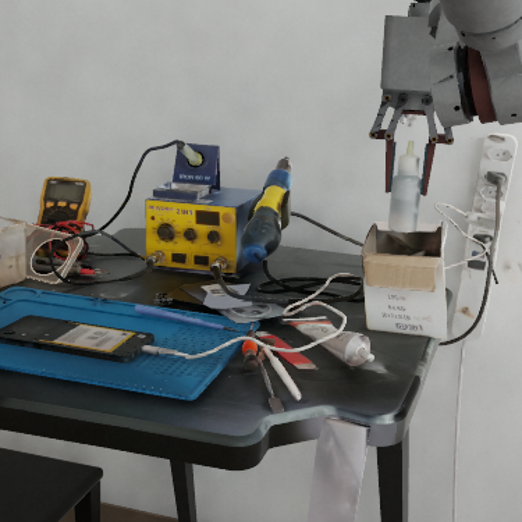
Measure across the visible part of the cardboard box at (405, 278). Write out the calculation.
Physical span ≈ 10.4 cm
Edges: (363, 278), (445, 279)
Apparent span = √((445 − 363)² + (279 − 278)²) = 82 px
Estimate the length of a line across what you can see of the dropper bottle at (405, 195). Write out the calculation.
Physical span ≈ 6.9 cm
Edges: (402, 232), (407, 175)
Apparent span = √((407 − 402)² + (232 − 175)²) = 57 px
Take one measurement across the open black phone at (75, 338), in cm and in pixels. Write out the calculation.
Physical span ≈ 20.8 cm
Edges: (3, 327), (175, 354)
Apparent span = √((175 − 3)² + (354 − 327)²) = 174 px
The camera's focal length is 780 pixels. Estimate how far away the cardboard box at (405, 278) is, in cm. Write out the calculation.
Distance from the camera = focal length × physical span / apparent span = 780 × 10.4 / 82 = 98.9 cm
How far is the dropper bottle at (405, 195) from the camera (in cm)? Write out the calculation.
Distance from the camera = focal length × physical span / apparent span = 780 × 6.9 / 57 = 94.4 cm
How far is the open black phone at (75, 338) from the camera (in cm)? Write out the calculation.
Distance from the camera = focal length × physical span / apparent span = 780 × 20.8 / 174 = 93.2 cm
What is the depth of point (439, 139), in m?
0.92
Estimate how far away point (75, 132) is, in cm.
148.2
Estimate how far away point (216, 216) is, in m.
1.15
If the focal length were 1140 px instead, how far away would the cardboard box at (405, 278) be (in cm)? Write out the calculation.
Distance from the camera = focal length × physical span / apparent span = 1140 × 10.4 / 82 = 144.6 cm
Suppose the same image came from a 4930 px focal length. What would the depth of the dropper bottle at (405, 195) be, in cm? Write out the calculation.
Distance from the camera = focal length × physical span / apparent span = 4930 × 6.9 / 57 = 596.8 cm
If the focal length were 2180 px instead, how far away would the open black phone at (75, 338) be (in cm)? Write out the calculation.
Distance from the camera = focal length × physical span / apparent span = 2180 × 20.8 / 174 = 260.6 cm
